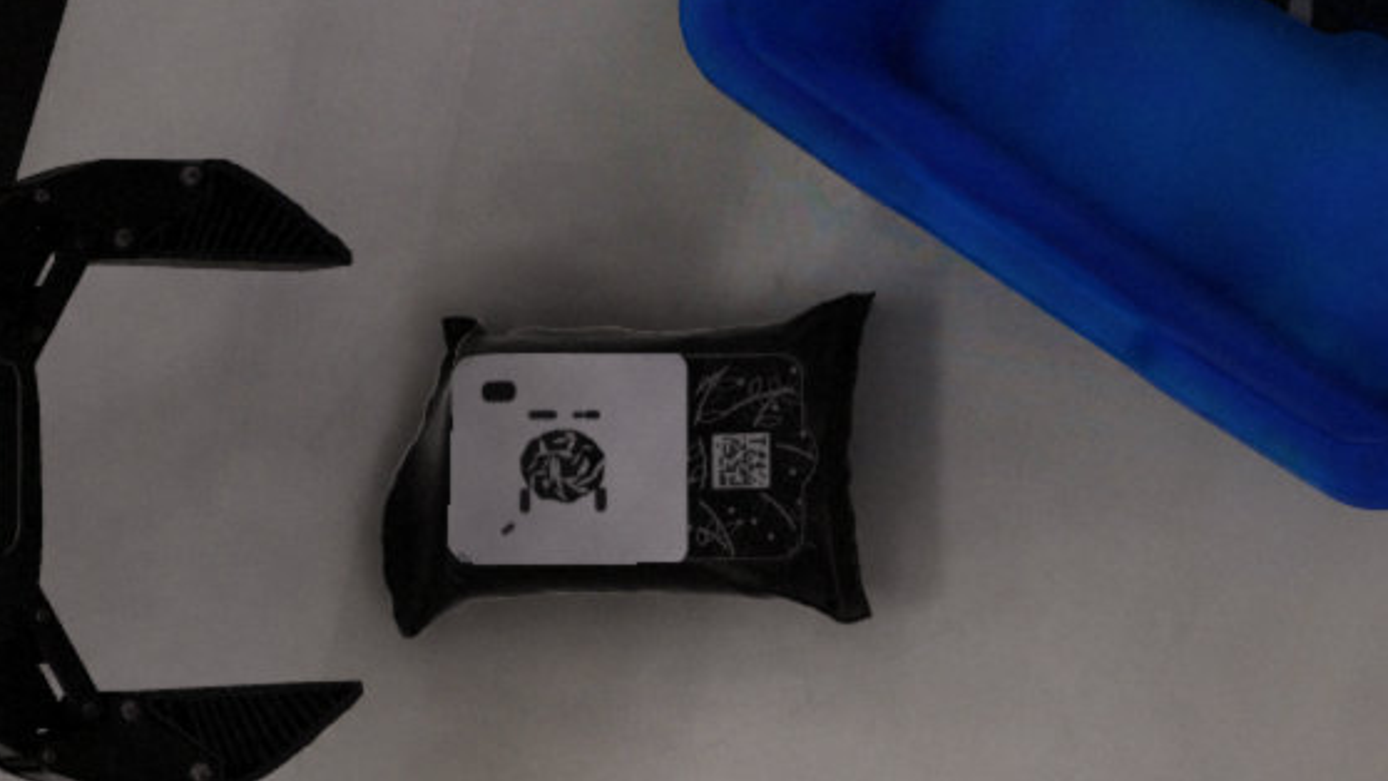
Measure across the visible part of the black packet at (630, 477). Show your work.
Real size: about 7.0 cm
Endpoints: (625, 328), (634, 594)
Apparent size = sqrt((634 - 625)^2 + (594 - 328)^2) = 266 px
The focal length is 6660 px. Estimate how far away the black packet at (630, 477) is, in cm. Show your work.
Distance = focal length * real size / apparent size = 6660 * 7.0 / 266 = 175.3 cm
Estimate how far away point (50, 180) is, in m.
1.606
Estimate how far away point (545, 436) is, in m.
1.715
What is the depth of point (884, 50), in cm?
174.5
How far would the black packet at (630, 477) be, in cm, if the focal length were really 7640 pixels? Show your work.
Distance = focal length * real size / apparent size = 7640 * 7.0 / 266 = 201.1 cm
